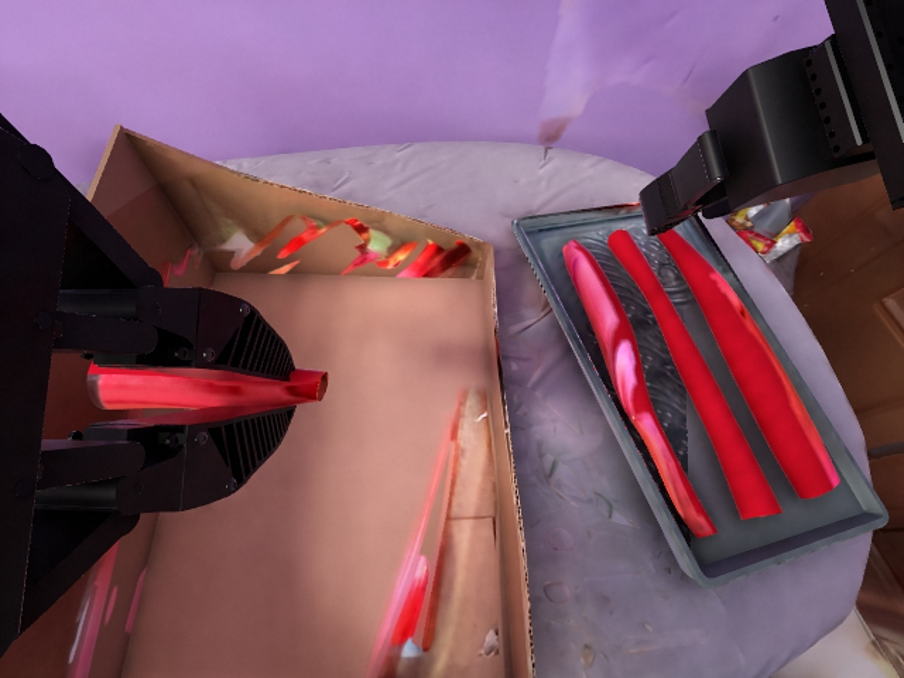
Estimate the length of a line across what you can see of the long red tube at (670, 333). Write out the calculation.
Real size ≈ 25.1 cm
Edges: (619, 230), (762, 516)
Size in pixels = √((762 - 619)² + (516 - 230)²) = 320 px
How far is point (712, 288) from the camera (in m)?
0.384
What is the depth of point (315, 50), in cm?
38.8
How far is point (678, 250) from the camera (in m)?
0.411
